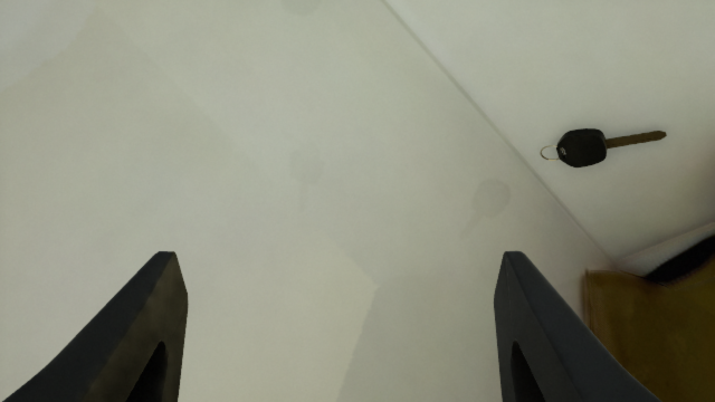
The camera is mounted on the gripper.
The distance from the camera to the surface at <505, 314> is 4.4 inches.
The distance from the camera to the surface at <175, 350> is 4.5 inches.
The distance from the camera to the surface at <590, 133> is 20.6 inches.
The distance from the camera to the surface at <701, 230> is 21.3 inches.
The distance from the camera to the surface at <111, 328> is 3.6 inches.
